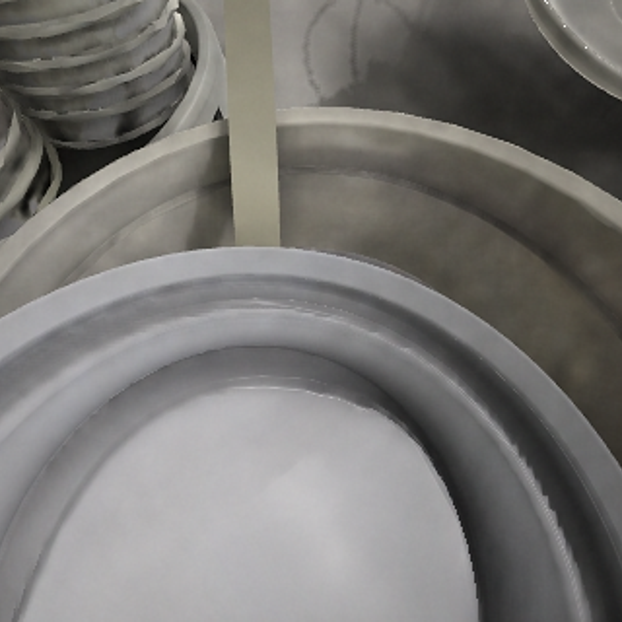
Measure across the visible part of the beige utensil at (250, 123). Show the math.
Real span ≈ 1.1 cm
Edge pixels: (229, 124), (275, 122)
Span in the image = √((275 - 229)² + (124 - 122)²) = 46 px
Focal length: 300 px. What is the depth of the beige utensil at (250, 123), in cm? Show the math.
Depth = focal length × real span / span in the image = 300 × 1.1 / 46 = 7.2 cm
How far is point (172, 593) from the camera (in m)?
0.040
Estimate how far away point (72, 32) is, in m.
0.102
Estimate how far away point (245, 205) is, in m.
0.073
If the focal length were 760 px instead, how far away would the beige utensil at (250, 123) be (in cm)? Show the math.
Depth = focal length × real span / span in the image = 760 × 1.1 / 46 = 18.2 cm
